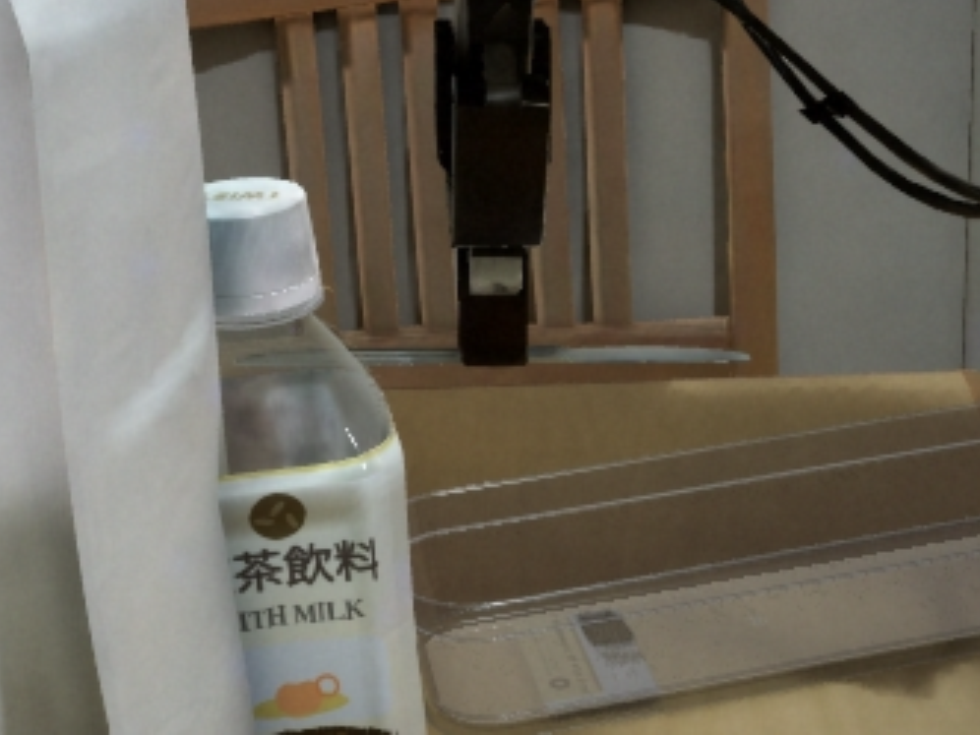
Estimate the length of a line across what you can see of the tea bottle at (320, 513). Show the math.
True size: about 4.1 cm
Edges: (221, 522), (406, 506)
Size in the image = sqrt((406 - 221)^2 + (522 - 506)^2) = 186 px
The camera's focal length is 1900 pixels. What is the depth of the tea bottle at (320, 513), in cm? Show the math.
Distance from the camera = focal length * true size / size in the image = 1900 * 4.1 / 186 = 41.9 cm
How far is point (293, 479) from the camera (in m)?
0.41
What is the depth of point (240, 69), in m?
1.49
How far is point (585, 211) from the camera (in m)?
1.51
